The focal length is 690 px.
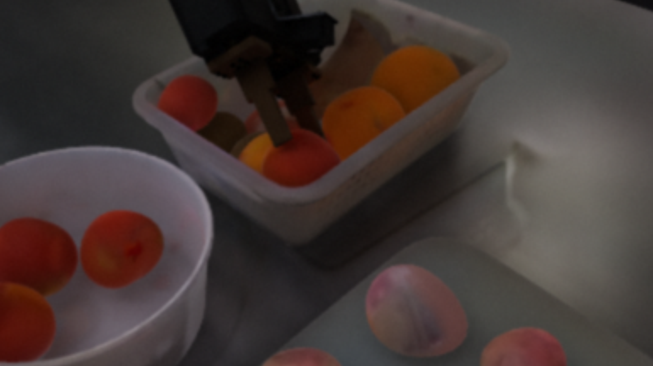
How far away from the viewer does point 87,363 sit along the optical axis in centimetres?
36.5

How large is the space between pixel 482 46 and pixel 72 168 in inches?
13.60

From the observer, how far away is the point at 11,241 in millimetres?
447

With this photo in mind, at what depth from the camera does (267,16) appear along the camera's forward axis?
0.473 metres

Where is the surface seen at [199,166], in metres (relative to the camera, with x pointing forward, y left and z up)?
(0.534, 0.099, 0.013)

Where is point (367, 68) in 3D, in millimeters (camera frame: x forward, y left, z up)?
(634, -37, 105)

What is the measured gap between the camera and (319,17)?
47.2 centimetres

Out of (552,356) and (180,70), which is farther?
(180,70)

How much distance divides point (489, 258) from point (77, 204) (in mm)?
301

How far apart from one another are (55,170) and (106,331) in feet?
0.403

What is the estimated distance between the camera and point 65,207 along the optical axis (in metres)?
0.508

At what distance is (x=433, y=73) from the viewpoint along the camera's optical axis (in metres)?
0.572

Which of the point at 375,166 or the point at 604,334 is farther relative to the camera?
the point at 375,166

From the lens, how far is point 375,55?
0.644 metres

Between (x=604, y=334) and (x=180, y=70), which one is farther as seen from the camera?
(x=180, y=70)

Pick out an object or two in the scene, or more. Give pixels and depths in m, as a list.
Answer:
- tomato (50, 248): 0.452 m

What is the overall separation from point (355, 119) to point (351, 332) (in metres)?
0.184

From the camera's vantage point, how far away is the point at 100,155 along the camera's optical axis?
1.611 ft
